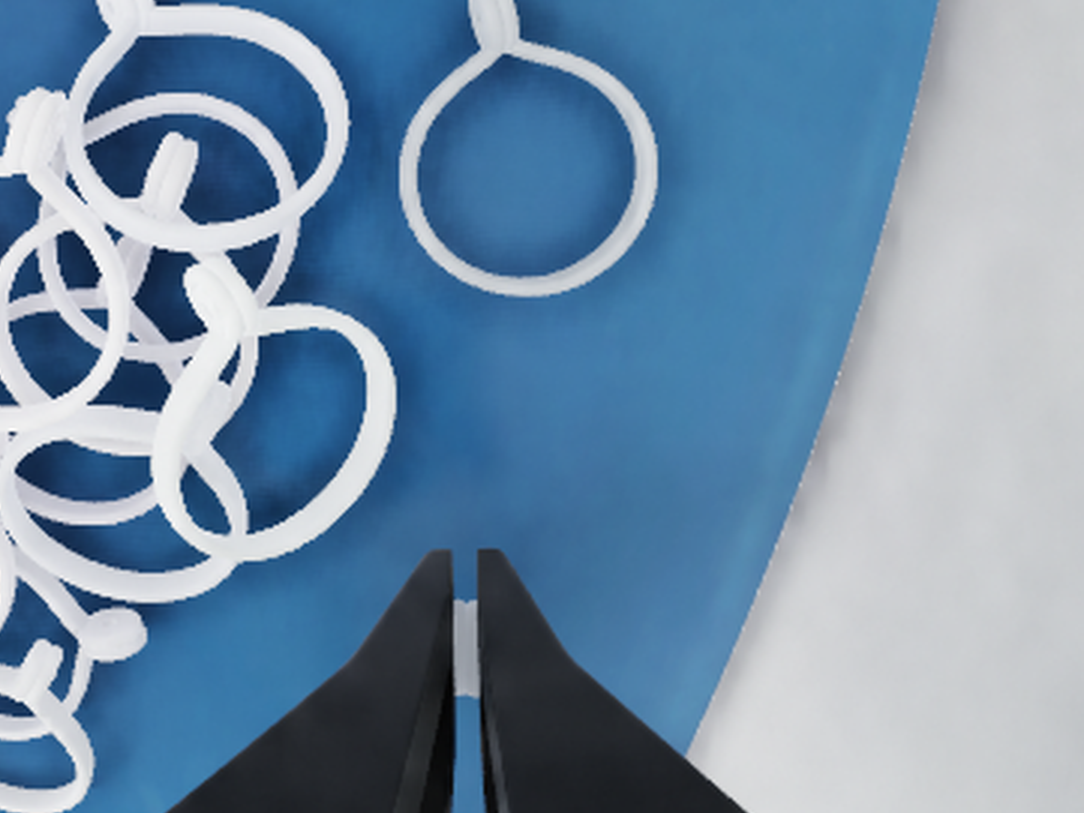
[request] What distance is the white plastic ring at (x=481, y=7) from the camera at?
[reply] I'd say 13.6 centimetres.
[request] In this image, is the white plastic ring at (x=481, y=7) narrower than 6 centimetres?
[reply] Yep
